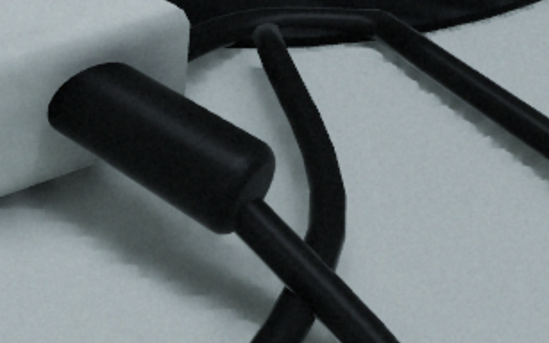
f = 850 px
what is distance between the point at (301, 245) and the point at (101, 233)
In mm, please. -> It's about 28 millimeters.
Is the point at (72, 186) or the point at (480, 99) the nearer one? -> The nearer one is the point at (72, 186).
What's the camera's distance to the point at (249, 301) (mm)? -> The depth is 108 millimeters.
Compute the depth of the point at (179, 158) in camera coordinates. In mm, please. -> It's about 95 millimeters away.
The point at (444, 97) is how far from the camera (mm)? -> Roughly 142 millimeters from the viewpoint.
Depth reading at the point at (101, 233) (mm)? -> The point at (101, 233) sits about 111 millimeters away.
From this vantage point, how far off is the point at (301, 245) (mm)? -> Depth: 99 millimeters.
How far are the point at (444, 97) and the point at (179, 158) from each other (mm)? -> It's about 62 millimeters.
